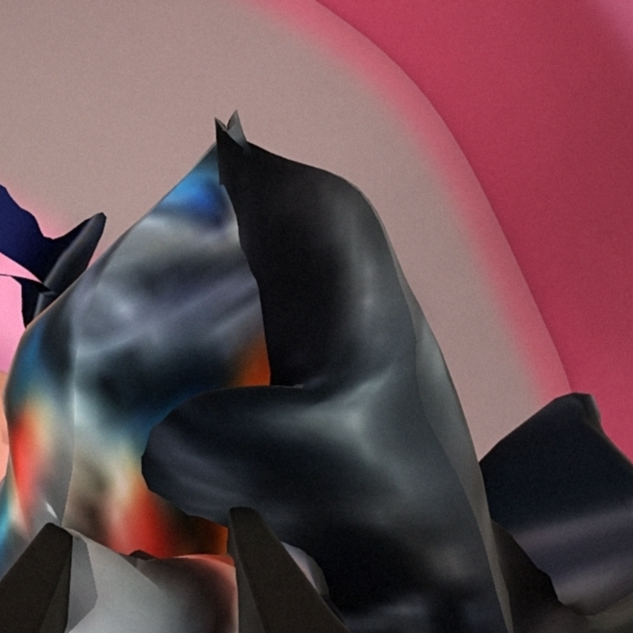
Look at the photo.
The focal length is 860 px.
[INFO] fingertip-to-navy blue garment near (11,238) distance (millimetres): 180
